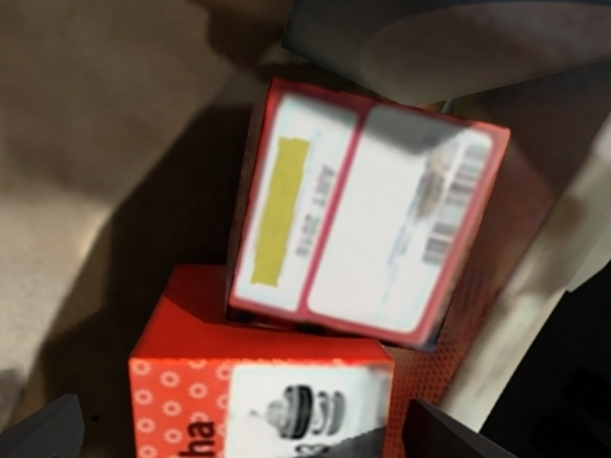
The distance between the lens and the red box near [260, 411] is 0.09 m.
The distance between the lens and the spot at [547, 20] is 0.09 m.
The distance between the lens and the spot at [310, 402] is 0.09 m.
